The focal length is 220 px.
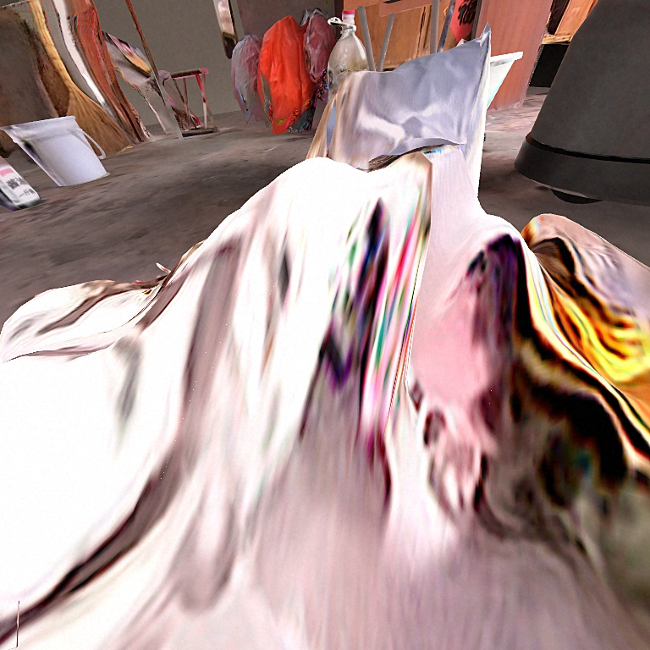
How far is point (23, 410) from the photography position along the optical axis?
0.11m

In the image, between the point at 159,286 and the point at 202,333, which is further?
the point at 159,286

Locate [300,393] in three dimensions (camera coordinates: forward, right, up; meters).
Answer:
(0.097, -0.010, -0.030)

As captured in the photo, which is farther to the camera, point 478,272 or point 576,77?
point 576,77

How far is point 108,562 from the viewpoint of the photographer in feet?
0.31

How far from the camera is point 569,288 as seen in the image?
0.14m

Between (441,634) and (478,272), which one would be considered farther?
(478,272)

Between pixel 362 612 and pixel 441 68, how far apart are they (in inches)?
14.12

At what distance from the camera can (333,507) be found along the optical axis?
0.09 m

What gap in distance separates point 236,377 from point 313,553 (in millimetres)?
76

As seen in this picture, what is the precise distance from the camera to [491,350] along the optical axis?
0.13m

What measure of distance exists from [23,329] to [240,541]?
0.23m

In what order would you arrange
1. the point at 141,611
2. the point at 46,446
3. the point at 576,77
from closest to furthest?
1. the point at 141,611
2. the point at 46,446
3. the point at 576,77

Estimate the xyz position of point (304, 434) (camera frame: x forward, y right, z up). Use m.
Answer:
(0.095, -0.009, -0.047)

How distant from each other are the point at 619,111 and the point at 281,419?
0.53 metres

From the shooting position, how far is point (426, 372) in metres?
0.13

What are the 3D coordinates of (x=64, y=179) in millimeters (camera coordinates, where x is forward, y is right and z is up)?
(974, -1131, 631)

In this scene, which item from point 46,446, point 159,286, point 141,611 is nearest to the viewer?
point 141,611

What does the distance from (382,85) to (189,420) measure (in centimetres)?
26.3

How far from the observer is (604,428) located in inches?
3.71

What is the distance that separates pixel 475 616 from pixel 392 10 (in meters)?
1.14

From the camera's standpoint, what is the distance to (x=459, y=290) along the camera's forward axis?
13.6 cm

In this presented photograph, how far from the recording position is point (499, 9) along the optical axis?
850 mm
